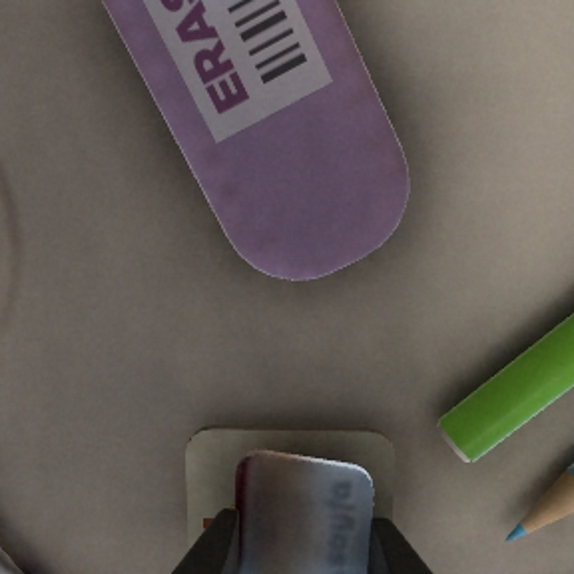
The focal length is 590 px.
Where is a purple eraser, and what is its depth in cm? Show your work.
Pixel: (218, 86)
Edges: (183, 155), (362, 60)
Size in the image = sqrt((362 - 183)**2 + (155 - 60)**2) = 203 px
Physical size ~ 2.8 cm
Depth = focal length * physical size / size in the image = 590 * 2.8 / 203 = 8.1 cm
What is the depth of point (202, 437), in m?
0.107
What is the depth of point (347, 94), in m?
0.081
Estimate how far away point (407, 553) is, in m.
0.086
